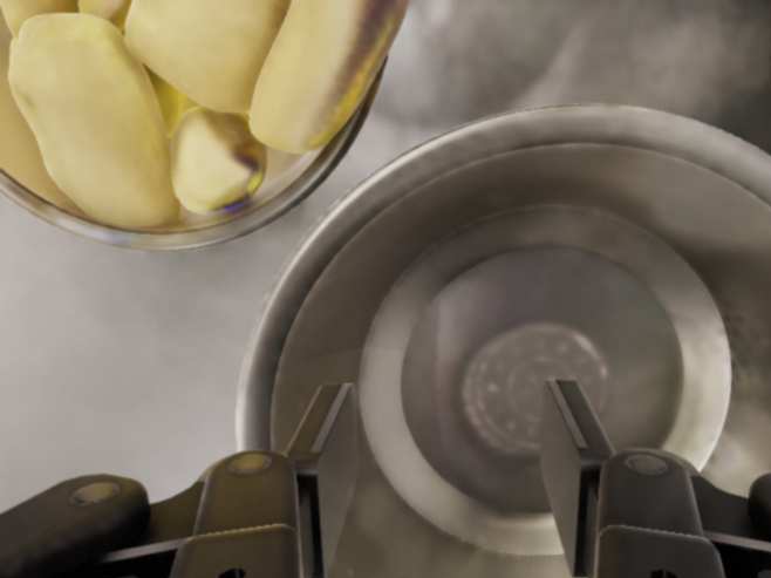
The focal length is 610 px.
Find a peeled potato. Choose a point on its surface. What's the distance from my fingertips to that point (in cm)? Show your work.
Where the fingertips would meet: pixel (449, 420), depth: about 13.2 cm
Peeled potato: pixel (309, 53), depth: about 18.3 cm
Forward = object depth - fingertip depth = 18.3 - 13.2 = 5.1 cm
Right of the fingertips: about -4.2 cm
Down from the fingertips: about -10.4 cm
Straight-line distance = sqrt(forward^2 + right^2 + down^2) = sqrt(5.1^2 + (-4.2)^2 + (-10.4)^2) = 12.3 cm
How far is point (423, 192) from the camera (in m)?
0.203
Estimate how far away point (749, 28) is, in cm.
26.0
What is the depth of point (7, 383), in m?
0.321
